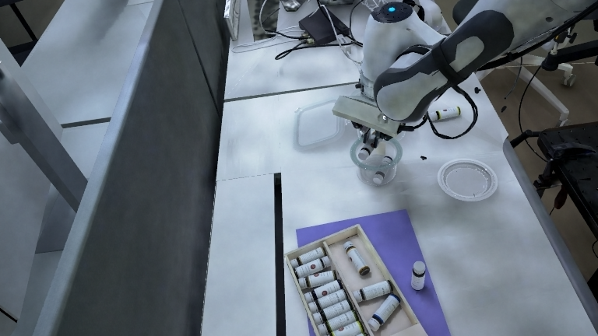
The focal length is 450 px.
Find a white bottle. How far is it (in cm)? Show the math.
Position in the image: (442, 113)
Endpoints: (436, 115), (460, 110)
Apparent size = √((460 − 436)² + (115 − 110)²) = 25 px
Physical size ≈ 6.4 cm
Depth = focal length × physical size / apparent size = 450 × 6.4 / 25 = 115.2 cm
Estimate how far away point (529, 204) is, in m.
1.005
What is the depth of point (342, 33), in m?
1.566
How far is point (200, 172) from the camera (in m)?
1.161
